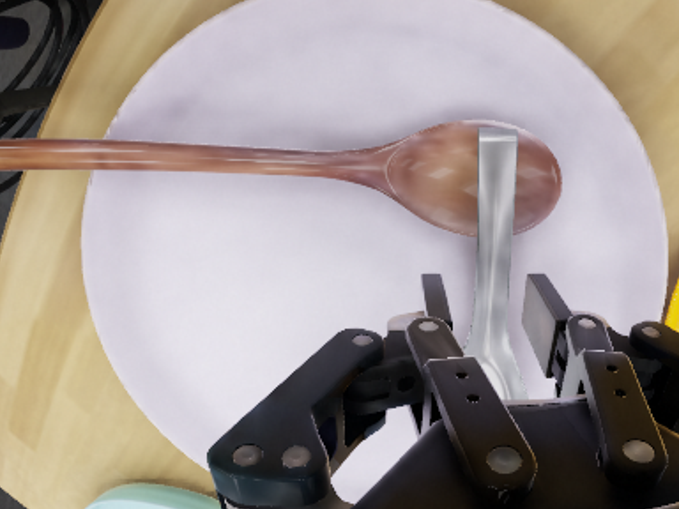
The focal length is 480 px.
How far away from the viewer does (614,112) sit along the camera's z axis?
139mm

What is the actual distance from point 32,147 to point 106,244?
0.055m

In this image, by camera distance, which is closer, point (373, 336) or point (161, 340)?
point (373, 336)

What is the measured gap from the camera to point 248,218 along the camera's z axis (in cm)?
19.0

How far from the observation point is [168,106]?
6.83 inches

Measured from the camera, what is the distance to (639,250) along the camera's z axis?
163 mm

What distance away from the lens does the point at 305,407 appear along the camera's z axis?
96 mm

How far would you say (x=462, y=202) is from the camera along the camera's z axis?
6.78 inches

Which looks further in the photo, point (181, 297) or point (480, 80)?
point (181, 297)

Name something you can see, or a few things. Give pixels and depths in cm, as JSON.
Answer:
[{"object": "silver spoon", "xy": [495, 338], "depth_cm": 19.0}, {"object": "wooden spoon", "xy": [448, 159], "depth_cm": 16.7}]

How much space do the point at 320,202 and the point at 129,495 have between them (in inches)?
8.41

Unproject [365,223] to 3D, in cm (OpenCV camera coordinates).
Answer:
(1.0, -1.2, 18.4)

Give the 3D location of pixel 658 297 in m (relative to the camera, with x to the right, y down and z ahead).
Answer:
(0.126, 0.016, 0.159)

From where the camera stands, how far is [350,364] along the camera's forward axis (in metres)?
0.111

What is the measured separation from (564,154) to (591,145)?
1.1cm

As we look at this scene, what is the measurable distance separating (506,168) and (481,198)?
0.014m

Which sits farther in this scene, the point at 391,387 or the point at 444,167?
the point at 444,167

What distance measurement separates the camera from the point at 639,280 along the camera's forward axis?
0.167 m
